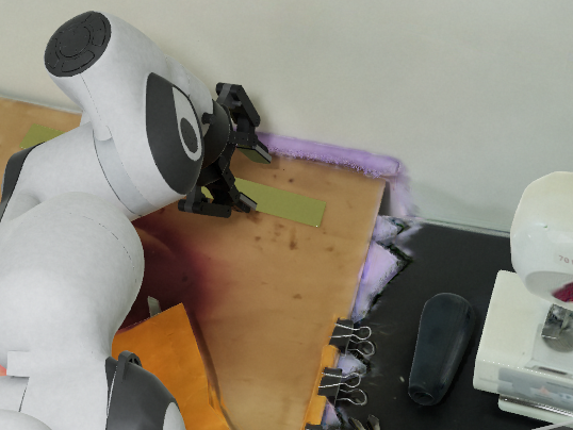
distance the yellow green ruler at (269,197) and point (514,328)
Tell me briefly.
Estimated: 1.0 ft.
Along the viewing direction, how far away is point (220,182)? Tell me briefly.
I'd say 7.2 ft.
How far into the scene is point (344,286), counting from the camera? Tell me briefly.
Maybe 7.2 ft.
